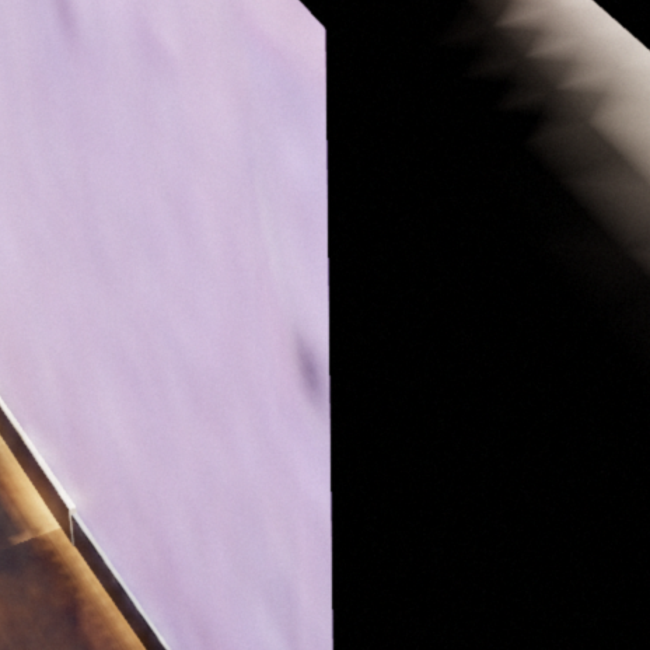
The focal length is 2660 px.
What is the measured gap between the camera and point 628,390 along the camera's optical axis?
9.169 feet

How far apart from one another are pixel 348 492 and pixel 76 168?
1.04 meters

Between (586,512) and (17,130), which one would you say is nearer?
(586,512)

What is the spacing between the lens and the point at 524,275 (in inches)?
115.29

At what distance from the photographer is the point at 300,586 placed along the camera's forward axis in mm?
4102

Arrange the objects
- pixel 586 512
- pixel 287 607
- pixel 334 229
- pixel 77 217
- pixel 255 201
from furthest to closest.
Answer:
pixel 77 217, pixel 287 607, pixel 255 201, pixel 334 229, pixel 586 512

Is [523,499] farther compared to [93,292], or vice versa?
[93,292]

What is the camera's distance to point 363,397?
11.391 ft

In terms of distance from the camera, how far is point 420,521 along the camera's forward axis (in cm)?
343.3

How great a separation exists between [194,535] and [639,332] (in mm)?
2334

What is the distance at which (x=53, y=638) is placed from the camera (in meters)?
5.00

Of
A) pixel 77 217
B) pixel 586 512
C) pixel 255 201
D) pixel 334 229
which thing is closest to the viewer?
pixel 586 512

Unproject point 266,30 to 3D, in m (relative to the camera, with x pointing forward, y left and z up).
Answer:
(3.501, 0.077, 0.388)

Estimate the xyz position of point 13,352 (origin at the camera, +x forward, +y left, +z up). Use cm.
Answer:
(517.4, 60.4, -5.3)

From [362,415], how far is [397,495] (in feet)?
0.38

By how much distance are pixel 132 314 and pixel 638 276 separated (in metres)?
2.19

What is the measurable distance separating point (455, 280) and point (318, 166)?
1.497 feet

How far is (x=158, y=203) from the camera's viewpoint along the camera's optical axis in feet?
13.51

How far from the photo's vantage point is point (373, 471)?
352.6 centimetres

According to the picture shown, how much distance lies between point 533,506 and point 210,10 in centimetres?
93.9

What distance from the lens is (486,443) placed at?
3166mm

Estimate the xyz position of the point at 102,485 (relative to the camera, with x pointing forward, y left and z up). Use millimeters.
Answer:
(4912, 409, -296)
